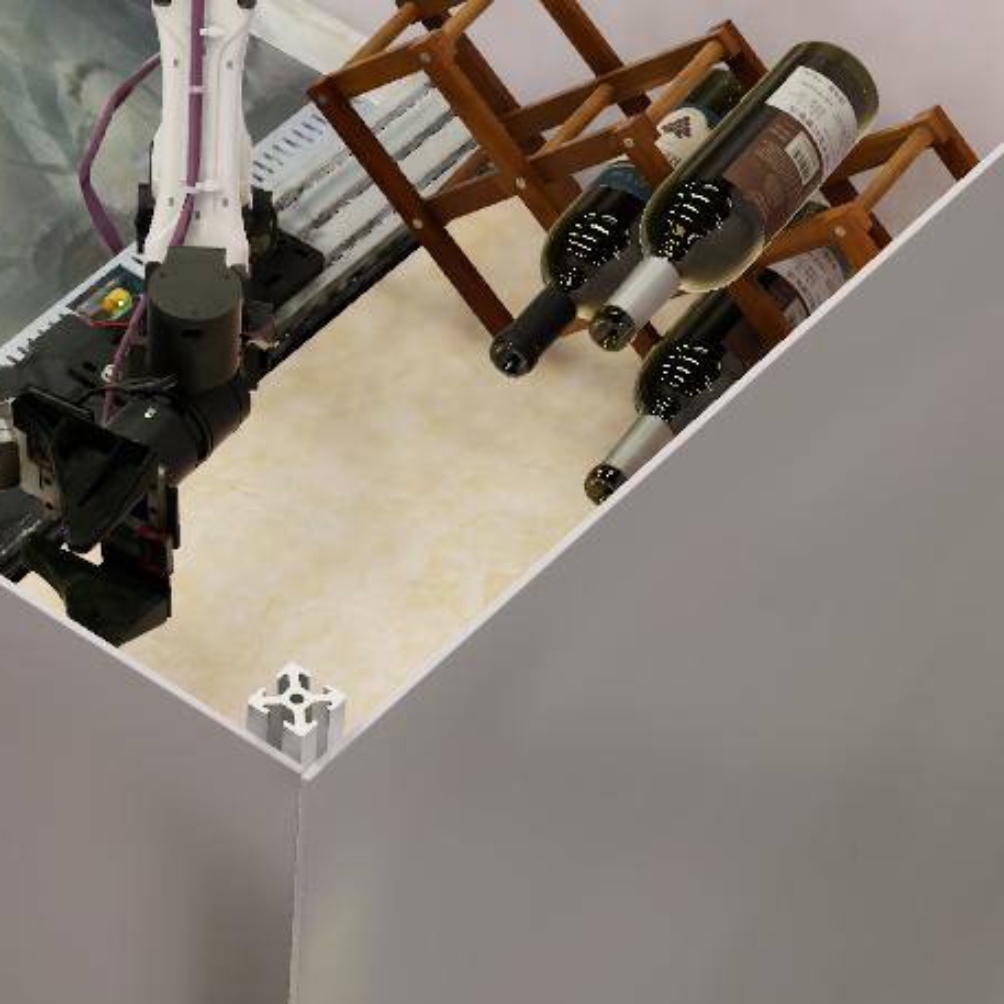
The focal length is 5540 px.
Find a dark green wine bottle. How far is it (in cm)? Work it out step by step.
Pixel: (721, 205)
Edges: (683, 161), (770, 243)
Span in pixels = sqrt((770 - 683)^2 + (243 - 161)^2) = 120 px
Physical span: about 7.5 cm
Distance = focal length * physical span / span in pixels = 5540 * 7.5 / 120 = 346.2 cm
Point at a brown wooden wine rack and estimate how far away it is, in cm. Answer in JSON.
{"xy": [578, 106], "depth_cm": 369.5}
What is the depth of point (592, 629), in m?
2.416
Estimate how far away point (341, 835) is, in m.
2.304
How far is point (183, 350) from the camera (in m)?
3.306
